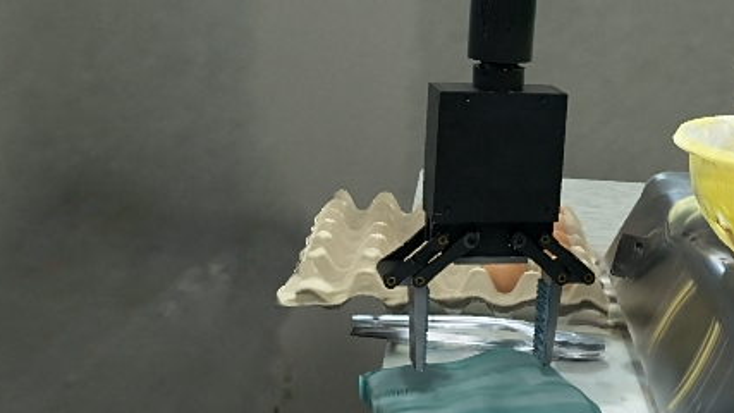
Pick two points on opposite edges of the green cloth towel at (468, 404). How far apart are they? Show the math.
Physical size: about 16.0 cm
Opposite edges: (369, 408), (591, 400)
Size in pixels = sqrt((591 - 369)^2 + (408 - 400)^2) = 222 px
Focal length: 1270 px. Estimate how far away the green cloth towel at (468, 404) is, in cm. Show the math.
Distance = focal length * physical size / size in pixels = 1270 * 16.0 / 222 = 91.5 cm
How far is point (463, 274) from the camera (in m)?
1.18
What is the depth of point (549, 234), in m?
0.91
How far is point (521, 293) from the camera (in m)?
1.13
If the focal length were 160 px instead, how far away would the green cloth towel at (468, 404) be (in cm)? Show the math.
Distance = focal length * physical size / size in pixels = 160 * 16.0 / 222 = 11.5 cm
